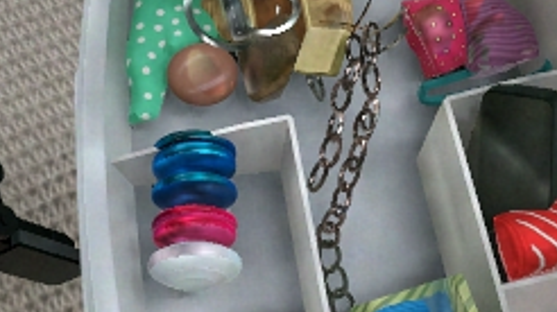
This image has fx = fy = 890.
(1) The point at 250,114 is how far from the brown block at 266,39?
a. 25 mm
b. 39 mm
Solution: a. 25 mm
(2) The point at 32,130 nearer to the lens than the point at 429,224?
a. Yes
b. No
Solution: b. No
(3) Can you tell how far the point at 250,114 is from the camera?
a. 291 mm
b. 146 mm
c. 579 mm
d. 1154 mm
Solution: a. 291 mm
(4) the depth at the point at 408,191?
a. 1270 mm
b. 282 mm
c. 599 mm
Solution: b. 282 mm
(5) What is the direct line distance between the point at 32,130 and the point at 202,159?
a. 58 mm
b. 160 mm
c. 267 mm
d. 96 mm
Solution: c. 267 mm
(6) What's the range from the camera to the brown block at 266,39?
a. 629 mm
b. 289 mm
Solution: b. 289 mm
